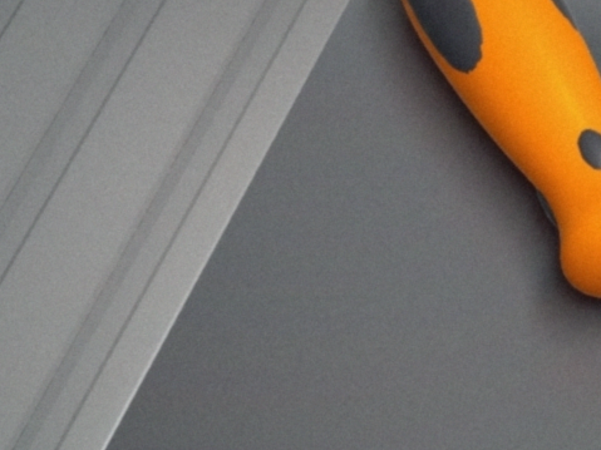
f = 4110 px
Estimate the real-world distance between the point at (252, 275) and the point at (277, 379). Around 3 centimetres.
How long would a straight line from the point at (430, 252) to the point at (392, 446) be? 5 centimetres
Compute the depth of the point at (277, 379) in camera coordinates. Around 89 centimetres.
